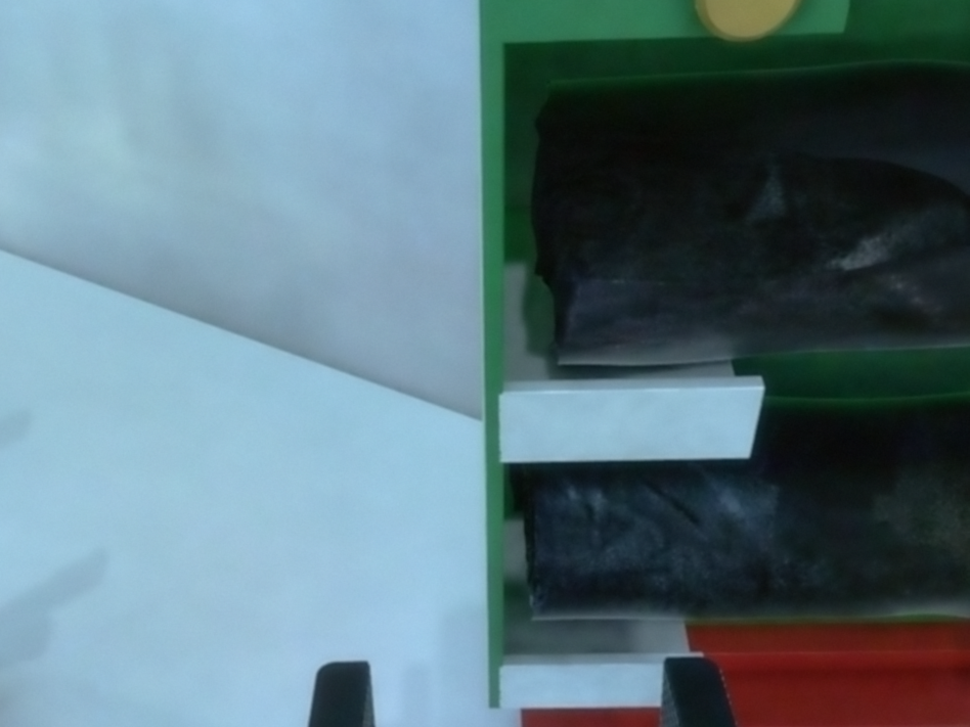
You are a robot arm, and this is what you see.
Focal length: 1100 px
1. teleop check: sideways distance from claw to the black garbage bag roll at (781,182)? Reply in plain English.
Roughly 3.8 centimeters to the right.
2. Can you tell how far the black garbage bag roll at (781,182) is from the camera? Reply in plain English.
The camera is 16.3 centimeters from the black garbage bag roll at (781,182).
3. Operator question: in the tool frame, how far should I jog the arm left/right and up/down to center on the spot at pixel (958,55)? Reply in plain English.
The alignment correction needed for the spot at pixel (958,55) in gripper coordinates is 8.6 centimeters to the right and 8.6 centimeters up.
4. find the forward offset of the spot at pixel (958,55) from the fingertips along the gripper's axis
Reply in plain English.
9.0 centimeters in the pointing direction.
